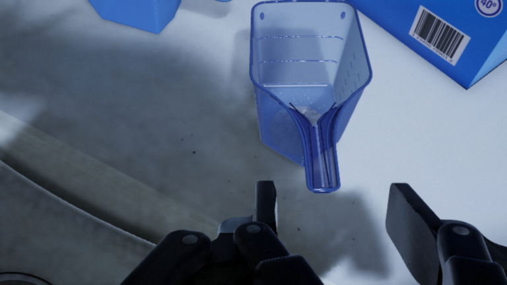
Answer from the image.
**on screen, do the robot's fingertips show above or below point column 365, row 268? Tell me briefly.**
The robot's fingertips appear above point column 365, row 268 in the 2D image.

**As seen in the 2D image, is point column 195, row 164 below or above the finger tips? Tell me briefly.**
In the 2D image, point column 195, row 164 is above the finger tips.

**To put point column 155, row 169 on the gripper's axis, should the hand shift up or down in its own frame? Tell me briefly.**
Go down.

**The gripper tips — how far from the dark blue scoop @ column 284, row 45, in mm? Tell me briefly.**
Around 139 mm to the dark blue scoop @ column 284, row 45.

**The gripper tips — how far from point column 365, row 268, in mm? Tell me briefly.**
Around 89 mm to point column 365, row 268.

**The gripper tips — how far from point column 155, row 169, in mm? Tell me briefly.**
Around 138 mm to point column 155, row 169.

